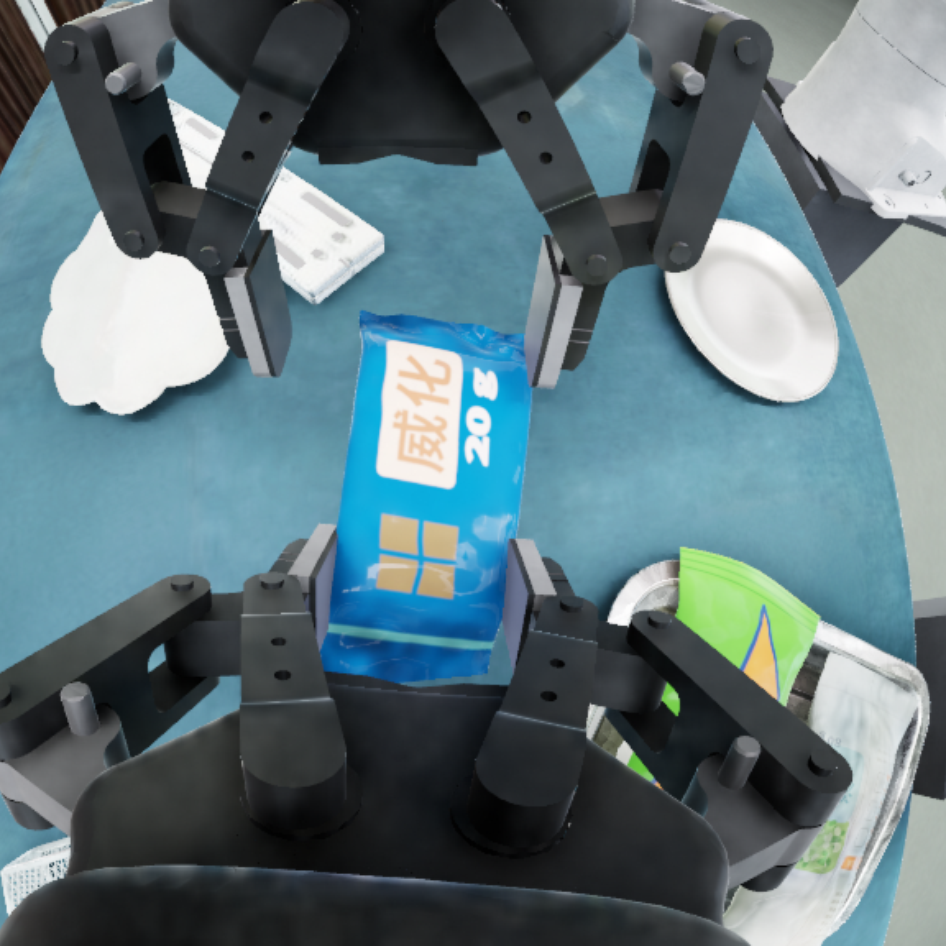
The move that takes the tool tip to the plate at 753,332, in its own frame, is twenty-one centimetres to the right, eight centimetres up and eighteen centimetres forward.
